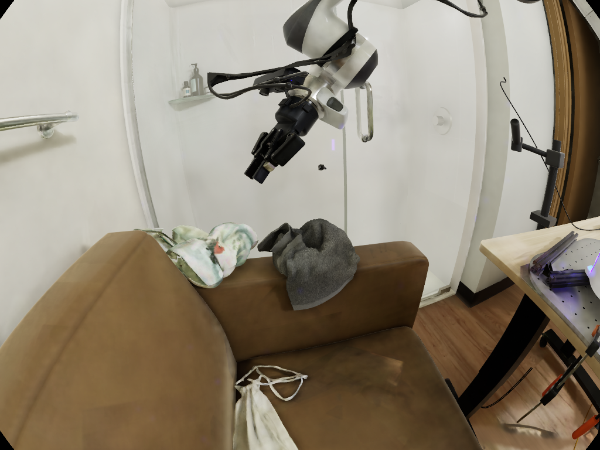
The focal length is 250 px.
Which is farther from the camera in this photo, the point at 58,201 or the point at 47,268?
the point at 58,201

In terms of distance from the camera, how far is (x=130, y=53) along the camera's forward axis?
57.7cm

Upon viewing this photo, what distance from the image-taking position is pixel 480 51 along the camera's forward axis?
0.793m

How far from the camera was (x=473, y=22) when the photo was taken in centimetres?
74.4

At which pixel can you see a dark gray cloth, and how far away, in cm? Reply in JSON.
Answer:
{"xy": [330, 268], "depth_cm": 48.2}

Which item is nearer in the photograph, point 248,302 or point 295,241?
point 295,241

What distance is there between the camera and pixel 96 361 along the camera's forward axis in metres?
0.192

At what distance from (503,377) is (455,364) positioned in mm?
588

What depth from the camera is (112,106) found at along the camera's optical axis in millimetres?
548

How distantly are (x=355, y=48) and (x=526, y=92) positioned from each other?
3.802ft

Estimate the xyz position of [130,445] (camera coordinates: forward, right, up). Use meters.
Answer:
(0.153, -0.187, -0.244)

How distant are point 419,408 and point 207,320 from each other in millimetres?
494

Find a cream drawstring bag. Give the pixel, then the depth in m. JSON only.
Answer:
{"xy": [254, 407], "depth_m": 0.425}

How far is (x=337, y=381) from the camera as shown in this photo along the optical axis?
0.501 metres

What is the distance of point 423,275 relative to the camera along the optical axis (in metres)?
0.583

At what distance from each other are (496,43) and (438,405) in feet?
4.630

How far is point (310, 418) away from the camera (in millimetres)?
422

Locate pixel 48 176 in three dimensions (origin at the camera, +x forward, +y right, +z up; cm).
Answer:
(30.4, -48.6, 9.5)

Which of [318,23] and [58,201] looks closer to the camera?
[318,23]
